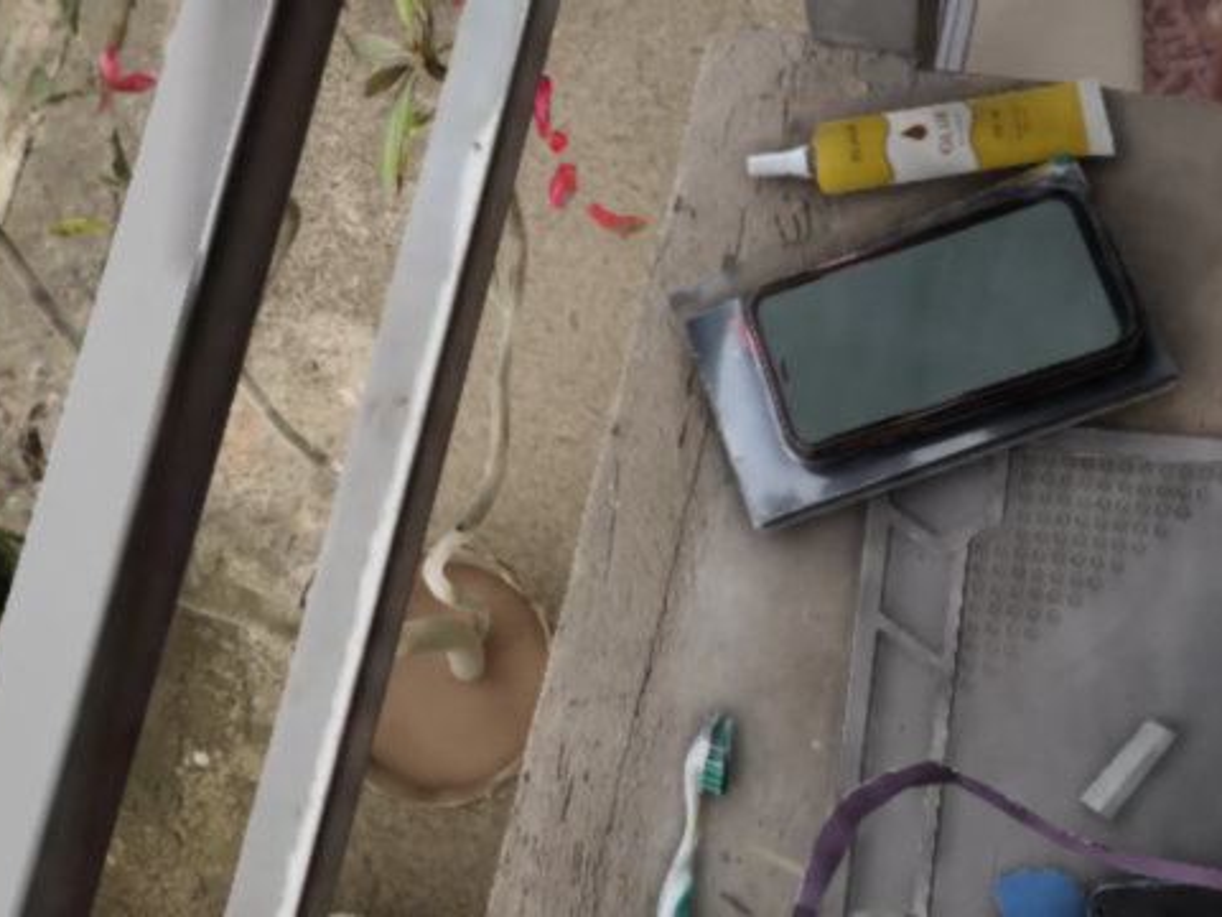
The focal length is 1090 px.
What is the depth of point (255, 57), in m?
0.252
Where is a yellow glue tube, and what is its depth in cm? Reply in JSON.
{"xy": [1006, 141], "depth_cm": 46.2}
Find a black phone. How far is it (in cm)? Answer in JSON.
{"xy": [999, 276], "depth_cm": 44.5}
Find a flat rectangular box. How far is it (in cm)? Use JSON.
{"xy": [739, 401], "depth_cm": 47.1}
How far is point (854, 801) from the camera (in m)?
0.269
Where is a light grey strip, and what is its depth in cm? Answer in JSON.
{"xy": [1121, 773], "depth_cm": 42.8}
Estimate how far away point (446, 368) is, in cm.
37.7
